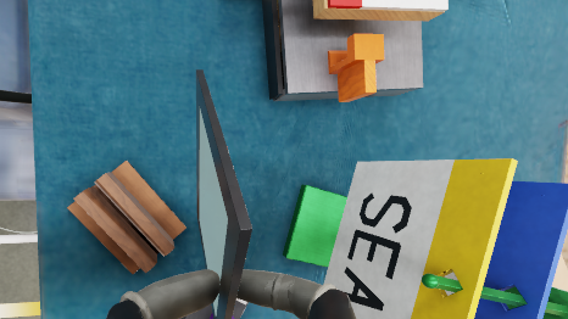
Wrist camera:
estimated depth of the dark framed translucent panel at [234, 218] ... 91 mm
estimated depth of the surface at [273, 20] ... 298 mm
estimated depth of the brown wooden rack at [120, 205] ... 222 mm
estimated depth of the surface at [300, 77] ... 297 mm
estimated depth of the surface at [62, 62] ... 235 mm
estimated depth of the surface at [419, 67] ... 360 mm
